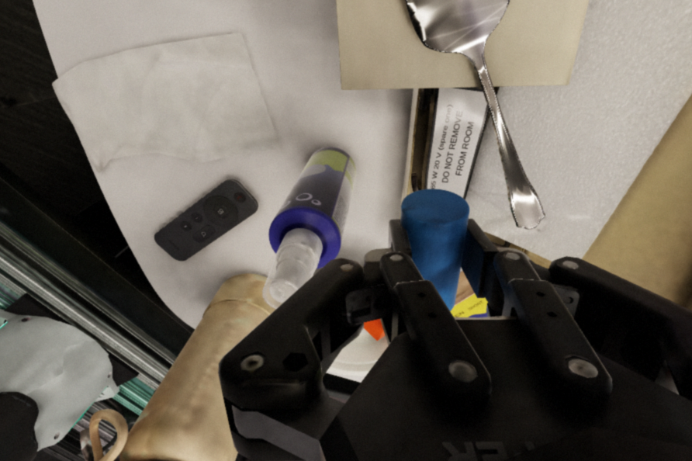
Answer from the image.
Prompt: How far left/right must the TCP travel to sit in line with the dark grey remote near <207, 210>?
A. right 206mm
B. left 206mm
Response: B

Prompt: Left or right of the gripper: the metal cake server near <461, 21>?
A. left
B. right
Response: B

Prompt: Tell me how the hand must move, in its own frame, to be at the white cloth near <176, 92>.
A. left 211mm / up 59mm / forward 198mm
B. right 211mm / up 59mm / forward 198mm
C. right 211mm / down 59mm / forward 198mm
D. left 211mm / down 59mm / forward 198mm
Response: A

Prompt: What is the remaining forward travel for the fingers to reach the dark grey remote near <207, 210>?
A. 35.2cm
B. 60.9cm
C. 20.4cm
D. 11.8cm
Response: C

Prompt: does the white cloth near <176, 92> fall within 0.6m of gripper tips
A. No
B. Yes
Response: B

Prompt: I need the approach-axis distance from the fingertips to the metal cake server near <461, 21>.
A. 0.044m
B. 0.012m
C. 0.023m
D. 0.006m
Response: A

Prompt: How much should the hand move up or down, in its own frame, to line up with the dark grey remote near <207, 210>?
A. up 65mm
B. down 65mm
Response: B

